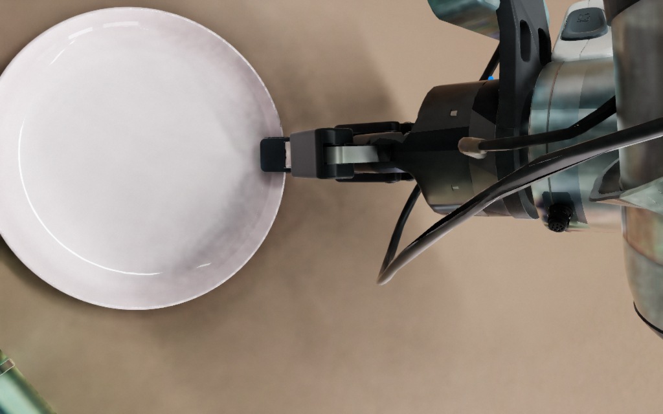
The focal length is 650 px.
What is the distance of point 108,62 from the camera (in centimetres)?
40.6

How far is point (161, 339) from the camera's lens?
43.5 centimetres

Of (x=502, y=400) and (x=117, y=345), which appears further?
(x=502, y=400)

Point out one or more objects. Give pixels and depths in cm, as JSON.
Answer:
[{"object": "pale pink plate", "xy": [100, 151], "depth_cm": 40.7}]

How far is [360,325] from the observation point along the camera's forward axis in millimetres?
509

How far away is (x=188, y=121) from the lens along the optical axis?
43.1 centimetres

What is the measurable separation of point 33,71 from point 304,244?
8.35 inches

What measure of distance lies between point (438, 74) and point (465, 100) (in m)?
0.20

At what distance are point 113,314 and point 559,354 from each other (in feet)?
1.34

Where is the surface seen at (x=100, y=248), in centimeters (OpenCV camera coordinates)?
(-14.5, 2.6, 40.9)

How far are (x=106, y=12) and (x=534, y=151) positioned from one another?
0.26 m

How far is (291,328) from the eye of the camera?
1.576 feet

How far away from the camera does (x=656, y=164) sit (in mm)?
203

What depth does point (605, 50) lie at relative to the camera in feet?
1.04

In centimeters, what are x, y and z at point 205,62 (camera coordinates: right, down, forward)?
(-8.3, -9.5, 43.1)

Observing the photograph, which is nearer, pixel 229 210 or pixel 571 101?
pixel 571 101

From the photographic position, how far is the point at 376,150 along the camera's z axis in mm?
358

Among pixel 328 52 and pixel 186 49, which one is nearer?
pixel 186 49
